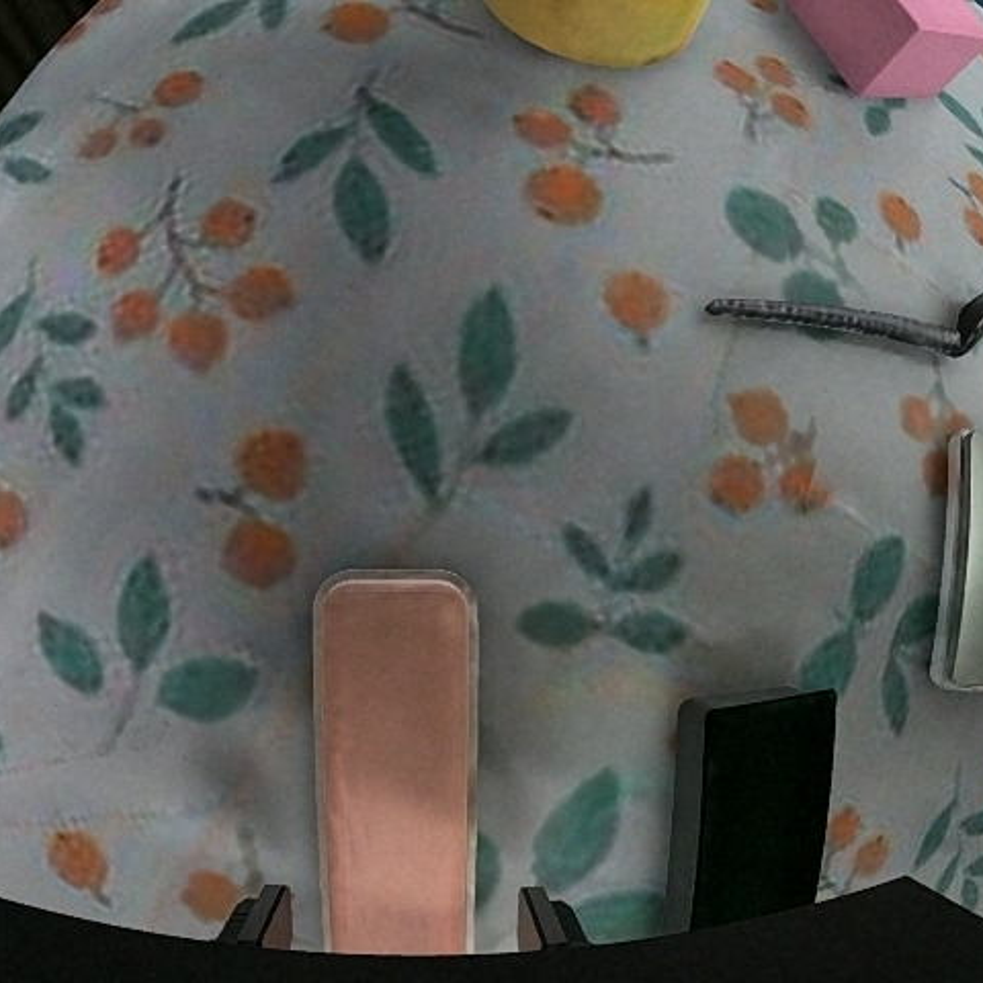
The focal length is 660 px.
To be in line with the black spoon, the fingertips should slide 185 mm right.
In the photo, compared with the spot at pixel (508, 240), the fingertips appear lower.
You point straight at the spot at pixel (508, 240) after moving 36 mm right and 219 mm up.
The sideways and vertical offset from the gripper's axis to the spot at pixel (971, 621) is 217 mm right and 78 mm up.
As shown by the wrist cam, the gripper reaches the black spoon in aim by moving up.
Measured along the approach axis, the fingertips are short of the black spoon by 11 mm.
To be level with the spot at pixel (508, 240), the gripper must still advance 23 mm.
